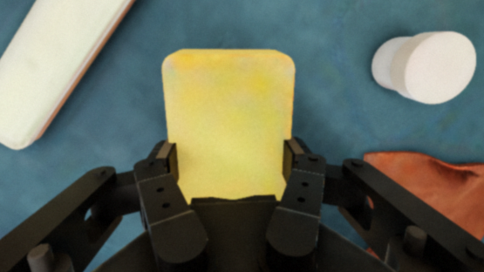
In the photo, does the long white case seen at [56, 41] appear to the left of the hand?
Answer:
Yep
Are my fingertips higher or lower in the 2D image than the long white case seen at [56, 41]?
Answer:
In the 2D image, the fingertips appear lower than the long white case seen at [56, 41].
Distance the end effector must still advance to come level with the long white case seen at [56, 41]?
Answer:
2.2 inches in the pointing direction.
